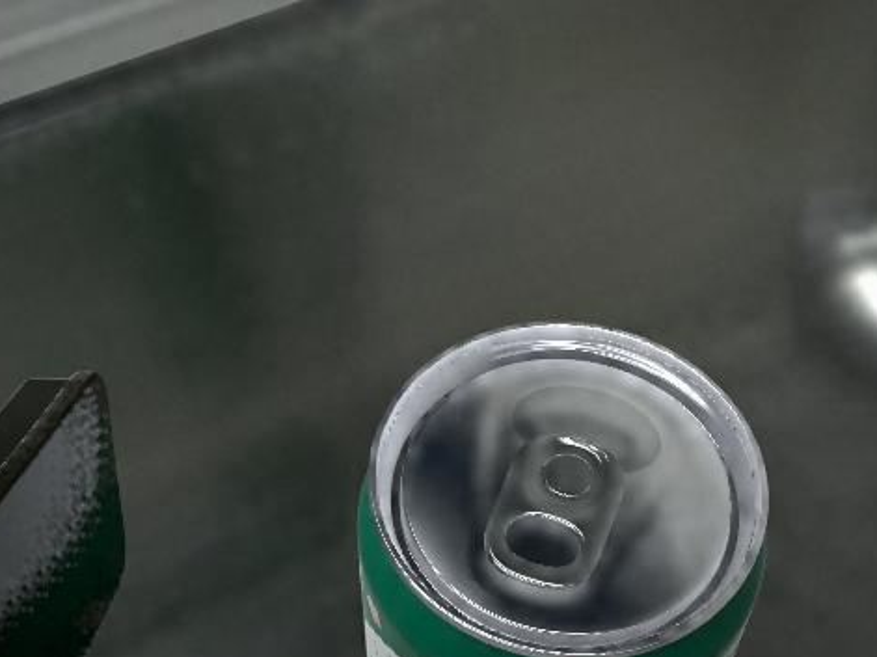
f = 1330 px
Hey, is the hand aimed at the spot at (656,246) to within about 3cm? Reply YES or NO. NO
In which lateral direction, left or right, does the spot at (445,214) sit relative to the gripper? The spot at (445,214)? left.
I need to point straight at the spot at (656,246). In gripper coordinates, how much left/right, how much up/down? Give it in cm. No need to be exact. Move 3cm to the right and 3cm down.
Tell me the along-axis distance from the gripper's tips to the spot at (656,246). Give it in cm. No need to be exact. Around 16cm to go.
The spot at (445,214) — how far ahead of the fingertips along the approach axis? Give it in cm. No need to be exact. The spot at (445,214): 12cm.
